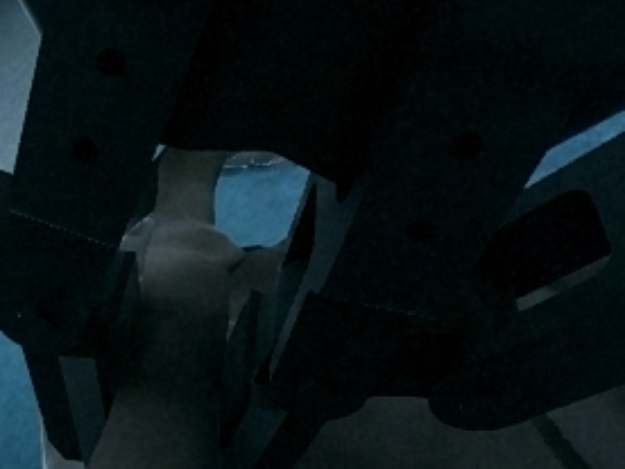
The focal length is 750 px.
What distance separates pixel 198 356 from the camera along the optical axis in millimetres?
105

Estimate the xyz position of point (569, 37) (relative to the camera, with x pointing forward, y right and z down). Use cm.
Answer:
(5.9, 1.6, -1.3)

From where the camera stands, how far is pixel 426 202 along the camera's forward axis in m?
0.070

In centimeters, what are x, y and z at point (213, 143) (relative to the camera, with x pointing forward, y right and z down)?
(7.4, -1.0, -0.9)

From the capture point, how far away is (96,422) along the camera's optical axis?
101 mm

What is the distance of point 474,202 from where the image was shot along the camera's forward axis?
70 millimetres

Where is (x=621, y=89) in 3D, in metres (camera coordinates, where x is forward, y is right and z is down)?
(0.071, 0.023, -0.011)

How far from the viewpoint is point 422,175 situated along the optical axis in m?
0.069

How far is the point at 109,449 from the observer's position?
8.5cm

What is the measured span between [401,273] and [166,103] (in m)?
0.028

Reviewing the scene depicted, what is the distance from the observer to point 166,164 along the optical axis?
0.169 meters

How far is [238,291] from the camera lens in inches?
13.81

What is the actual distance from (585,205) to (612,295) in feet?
0.060

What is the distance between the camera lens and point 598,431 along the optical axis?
323 millimetres
